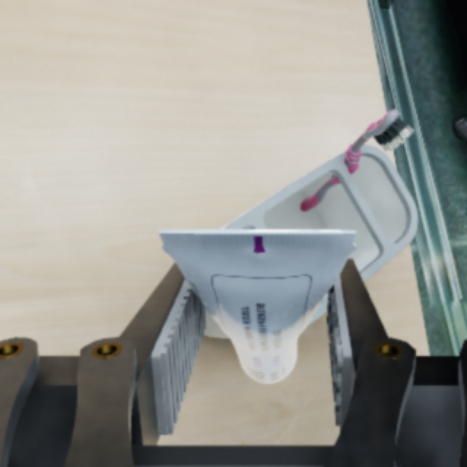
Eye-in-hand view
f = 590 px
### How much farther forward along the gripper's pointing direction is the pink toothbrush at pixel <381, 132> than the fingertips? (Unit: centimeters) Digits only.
17.7

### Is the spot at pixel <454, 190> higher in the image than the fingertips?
yes

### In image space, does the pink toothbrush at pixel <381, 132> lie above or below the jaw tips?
above

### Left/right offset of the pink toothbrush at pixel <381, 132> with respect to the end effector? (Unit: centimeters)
5.7 to the right

